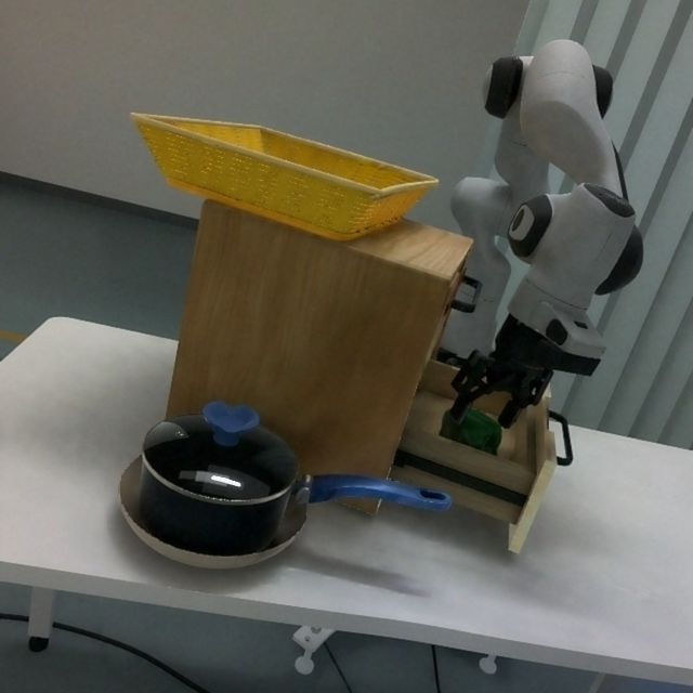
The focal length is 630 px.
Estimate the true distance between the yellow basket @ 279,167 and the point at 538,664.

1.55 m.

The point at 488,248 and the black pot @ 171,510: which is further from the camera?

The point at 488,248.

Next, the distance between the black pot @ 171,510 and the glass lid @ 193,461.

0.05 m.

Depth estimate for the yellow basket @ 279,167, please.

0.71 m.

In this photo, does the glass lid @ 193,461 lie less than 1 m from the point the shot was taken from? Yes or no?

Yes.

